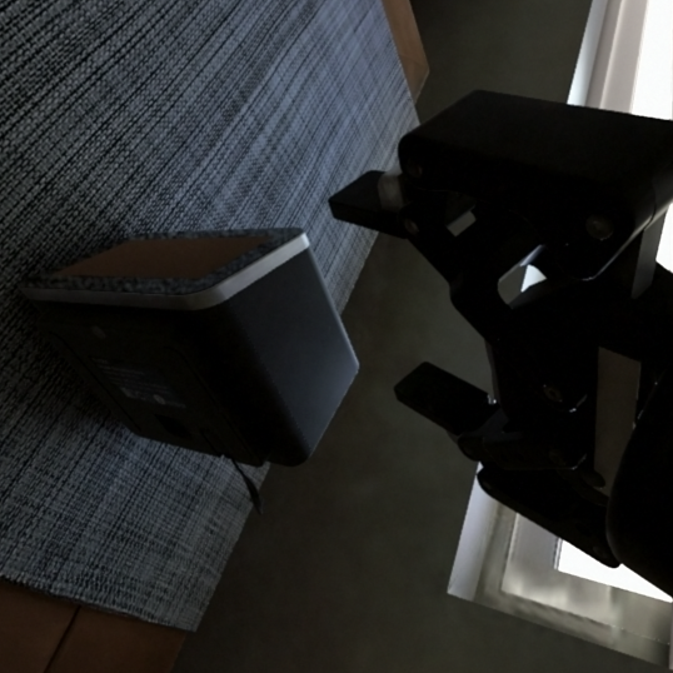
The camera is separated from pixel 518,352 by 13.4 cm.
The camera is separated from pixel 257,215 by 31.3 cm.
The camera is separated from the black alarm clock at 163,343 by 16.2 cm.
